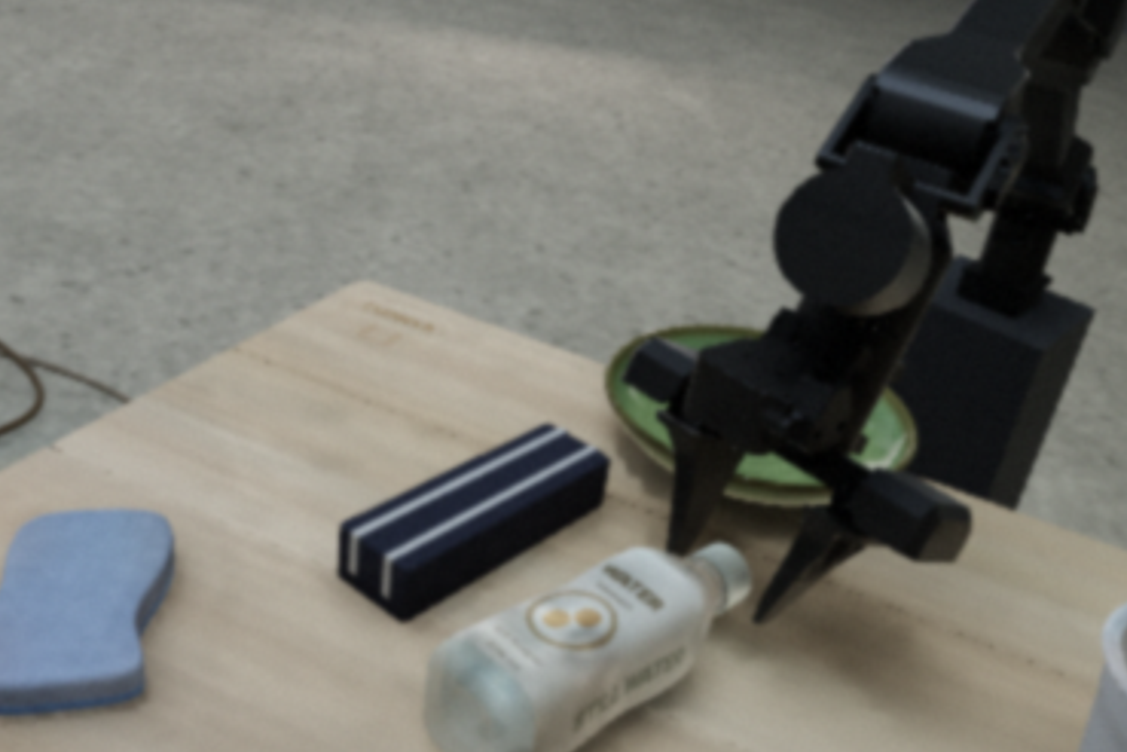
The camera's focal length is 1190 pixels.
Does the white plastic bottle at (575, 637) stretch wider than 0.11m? No
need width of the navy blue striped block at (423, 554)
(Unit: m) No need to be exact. 0.06
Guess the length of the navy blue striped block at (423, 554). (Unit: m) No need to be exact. 0.16
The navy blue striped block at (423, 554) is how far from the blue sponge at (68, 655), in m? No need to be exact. 0.16
